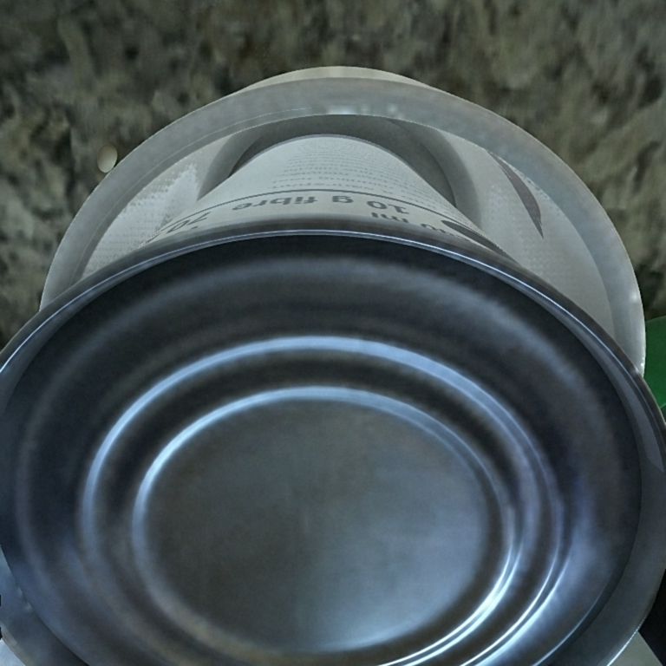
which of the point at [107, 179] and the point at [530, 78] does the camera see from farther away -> The point at [530, 78].
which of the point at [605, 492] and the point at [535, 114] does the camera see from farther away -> The point at [535, 114].
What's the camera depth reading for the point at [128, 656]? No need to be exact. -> Roughly 3 inches.
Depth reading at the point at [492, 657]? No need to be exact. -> Roughly 3 inches.
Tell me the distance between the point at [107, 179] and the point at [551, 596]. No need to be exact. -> Roughly 3 inches.
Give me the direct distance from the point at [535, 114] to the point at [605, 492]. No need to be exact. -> Roughly 5 inches.
